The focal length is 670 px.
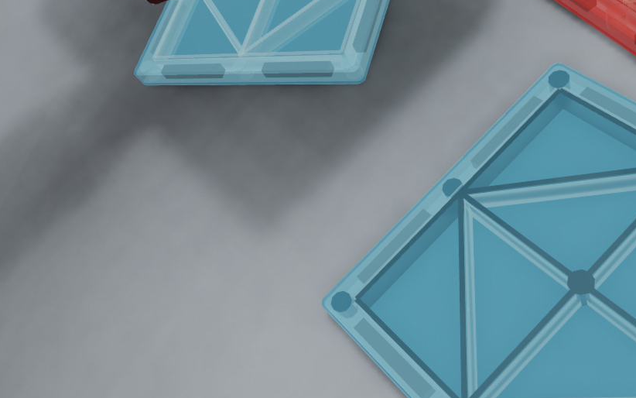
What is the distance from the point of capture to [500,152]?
0.14m

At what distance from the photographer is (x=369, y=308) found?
0.14 m

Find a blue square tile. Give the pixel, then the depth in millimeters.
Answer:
[589,212], 126 millimeters

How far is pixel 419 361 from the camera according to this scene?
0.412 ft

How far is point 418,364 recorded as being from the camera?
12.6 centimetres

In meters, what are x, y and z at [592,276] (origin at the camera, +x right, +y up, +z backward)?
(0.050, -0.014, -0.120)

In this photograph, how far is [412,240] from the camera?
0.454ft

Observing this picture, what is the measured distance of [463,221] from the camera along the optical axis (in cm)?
13.6

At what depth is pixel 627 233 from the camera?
4.76 inches

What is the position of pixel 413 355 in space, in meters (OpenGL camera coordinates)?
(0.018, -0.030, -0.127)

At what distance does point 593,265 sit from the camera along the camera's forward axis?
0.396 feet
